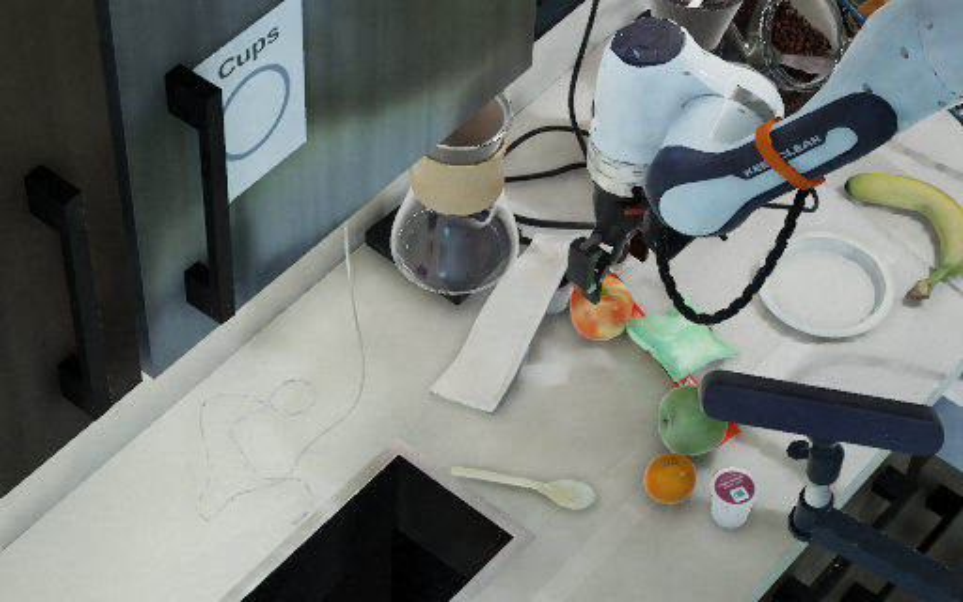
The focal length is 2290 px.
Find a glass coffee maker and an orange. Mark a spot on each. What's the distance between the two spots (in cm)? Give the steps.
Glass coffee maker: at (450, 247), depth: about 241.9 cm
Orange: at (679, 475), depth: about 230.4 cm
Gap across the image: about 32.8 cm
Depth gap = 241.9 - 230.4 = 11.5 cm
Distance = sqrt(gap across the image^2 + depth gap^2) = sqrt(32.8^2 + 11.5^2) = 34.8 cm
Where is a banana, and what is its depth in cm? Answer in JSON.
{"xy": [952, 234], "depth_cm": 254.6}
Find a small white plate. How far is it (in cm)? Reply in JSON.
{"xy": [828, 273], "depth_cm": 253.9}
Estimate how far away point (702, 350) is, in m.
2.431
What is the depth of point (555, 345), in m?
2.463
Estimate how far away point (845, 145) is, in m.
2.024
